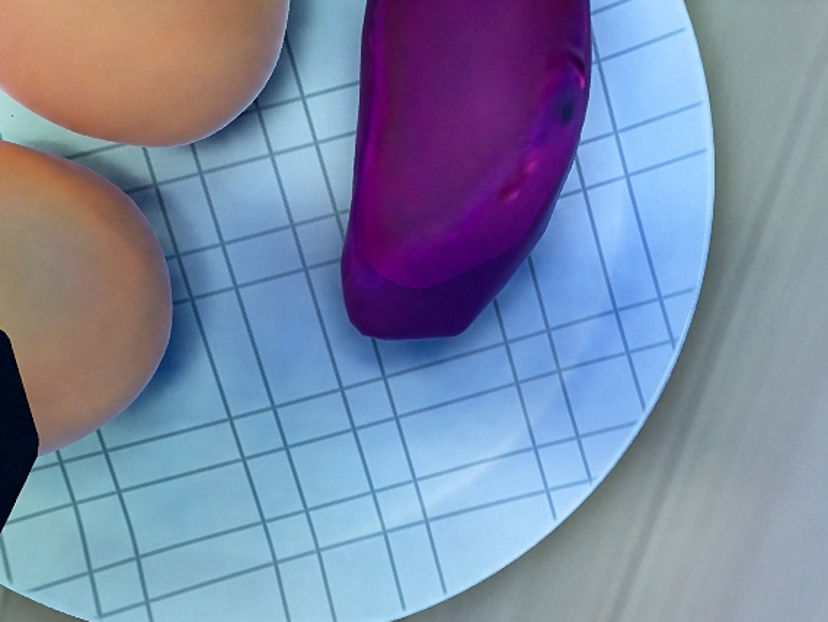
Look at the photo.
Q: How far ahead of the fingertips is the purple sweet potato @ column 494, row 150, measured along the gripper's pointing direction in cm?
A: I'd say 10.0 centimeters.
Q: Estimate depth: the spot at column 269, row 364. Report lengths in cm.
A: Somewhere near 21.9 centimeters.
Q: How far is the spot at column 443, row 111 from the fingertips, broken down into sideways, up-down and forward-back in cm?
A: Approximately 1.0 centimeters to the left, 0.8 centimeters up and 10.1 centimeters forward.
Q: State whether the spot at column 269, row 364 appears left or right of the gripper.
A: left
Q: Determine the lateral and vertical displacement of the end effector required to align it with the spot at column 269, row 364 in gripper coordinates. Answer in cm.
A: Aligning the claw with the spot at column 269, row 364 in the end effector's frame takes 6.2 centimeters to the left and 6.6 centimeters down.
